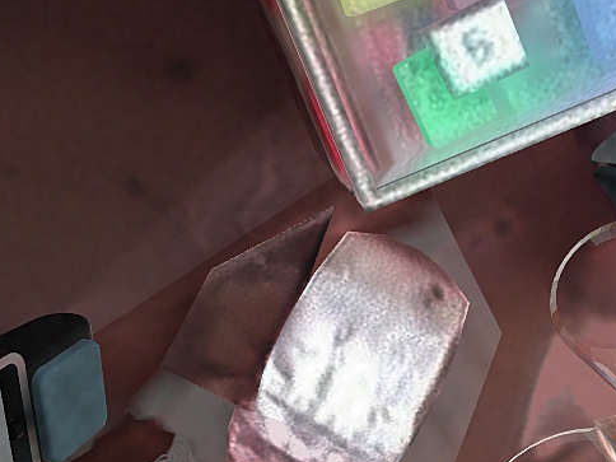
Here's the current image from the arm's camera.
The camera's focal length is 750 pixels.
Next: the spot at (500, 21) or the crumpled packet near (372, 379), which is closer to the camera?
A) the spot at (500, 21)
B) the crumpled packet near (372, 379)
A)
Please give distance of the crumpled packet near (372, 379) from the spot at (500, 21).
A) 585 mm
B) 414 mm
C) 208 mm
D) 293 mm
C)
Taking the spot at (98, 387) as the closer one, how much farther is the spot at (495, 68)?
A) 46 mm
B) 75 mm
B)
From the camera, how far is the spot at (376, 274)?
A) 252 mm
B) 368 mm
B)
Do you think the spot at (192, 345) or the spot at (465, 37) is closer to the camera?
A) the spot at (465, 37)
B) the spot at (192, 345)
A)
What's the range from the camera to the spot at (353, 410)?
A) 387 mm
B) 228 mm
A)
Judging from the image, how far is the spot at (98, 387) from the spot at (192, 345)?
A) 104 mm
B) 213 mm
B)
